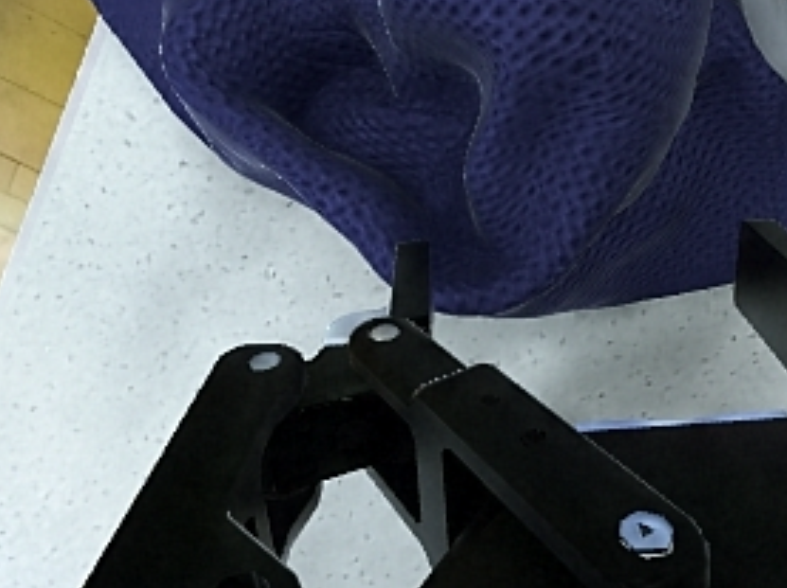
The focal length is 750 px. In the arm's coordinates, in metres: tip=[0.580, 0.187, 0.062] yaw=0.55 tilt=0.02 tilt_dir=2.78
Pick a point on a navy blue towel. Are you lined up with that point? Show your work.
Navy blue towel: pixel (456, 106)
Where the gripper would land: (551, 199)
Error right in the picture ≈ -0.025 m
Error up in the picture ≈ 0.020 m
Picture right, in the arm's axes = (cos(yaw), sin(yaw)) = (cos(0.55), sin(0.55)) = (0.853, 0.523)
Picture up, in the arm's axes = (-sin(yaw), cos(yaw)) = (-0.523, 0.853)
Move = error right × picture right + error up × picture up = -0.025 × (0.853, 0.523) + 0.020 × (-0.523, 0.853) = (-0.032, 0.004) m
New position = tip + move = (0.580, 0.187) + (-0.032, 0.004) = (0.548, 0.191) m
Length of the move = √((-0.032)² + 0.004²) = 0.032 m
Lined up (within 0.02 m)? 0.032 ≥ 0.02, so no
